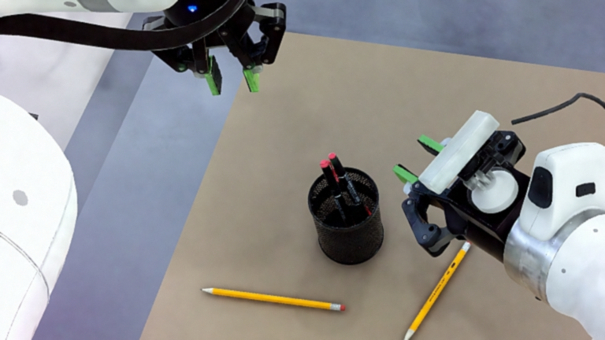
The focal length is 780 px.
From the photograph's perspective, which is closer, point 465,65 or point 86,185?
point 465,65

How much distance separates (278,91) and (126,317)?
1.041 metres

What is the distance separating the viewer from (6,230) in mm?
324

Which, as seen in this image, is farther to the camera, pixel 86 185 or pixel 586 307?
pixel 86 185

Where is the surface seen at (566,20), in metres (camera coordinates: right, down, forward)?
(0.753, -0.428, 2.223)

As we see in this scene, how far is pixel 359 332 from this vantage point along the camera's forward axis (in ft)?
3.020

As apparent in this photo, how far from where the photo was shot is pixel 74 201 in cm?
37.5

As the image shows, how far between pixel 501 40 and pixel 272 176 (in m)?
1.372

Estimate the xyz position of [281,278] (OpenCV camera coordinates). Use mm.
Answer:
(-26, 135, 971)

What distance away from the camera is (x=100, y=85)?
7.718 ft

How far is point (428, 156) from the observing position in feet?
3.377

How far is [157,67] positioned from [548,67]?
1.509 metres

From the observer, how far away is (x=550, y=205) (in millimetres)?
602

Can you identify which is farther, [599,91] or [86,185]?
[86,185]

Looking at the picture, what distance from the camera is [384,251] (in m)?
0.969

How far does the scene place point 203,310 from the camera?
37.94 inches

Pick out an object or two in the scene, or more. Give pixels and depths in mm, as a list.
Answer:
- yellow pencil (436,293): 924 mm
- black pen (352,194): 936 mm

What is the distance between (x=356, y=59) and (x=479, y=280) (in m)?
0.377
